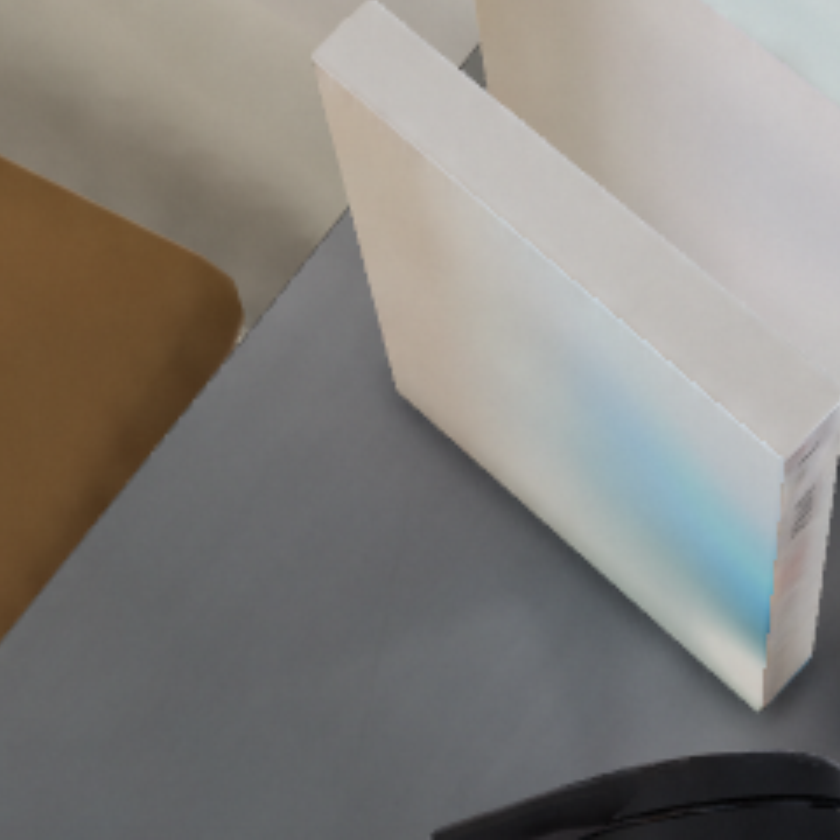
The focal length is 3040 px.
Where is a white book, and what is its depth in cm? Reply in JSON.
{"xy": [607, 313], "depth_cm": 69.1}
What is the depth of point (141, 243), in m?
1.26
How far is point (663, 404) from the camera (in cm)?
71.3
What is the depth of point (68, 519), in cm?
121.1
